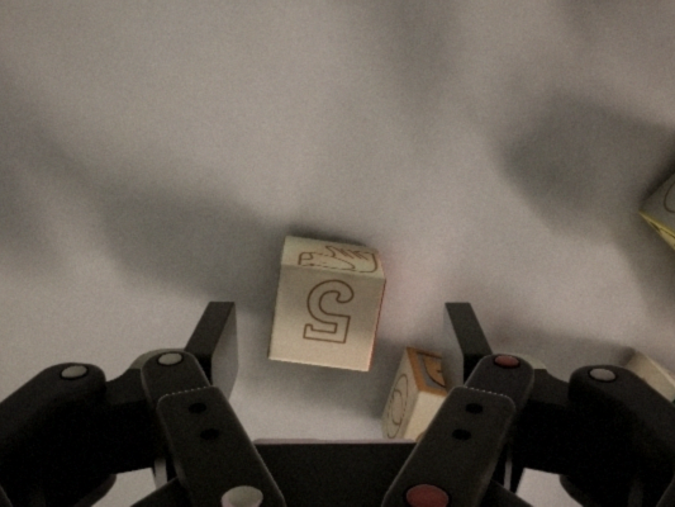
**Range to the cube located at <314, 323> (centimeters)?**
19.7 centimeters

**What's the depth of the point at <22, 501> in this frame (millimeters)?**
123 millimeters

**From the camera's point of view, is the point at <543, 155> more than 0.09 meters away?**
yes

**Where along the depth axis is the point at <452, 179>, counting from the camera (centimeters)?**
21.7 centimeters

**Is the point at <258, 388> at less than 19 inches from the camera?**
yes

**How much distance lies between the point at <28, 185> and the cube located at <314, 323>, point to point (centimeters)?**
10.0 centimeters

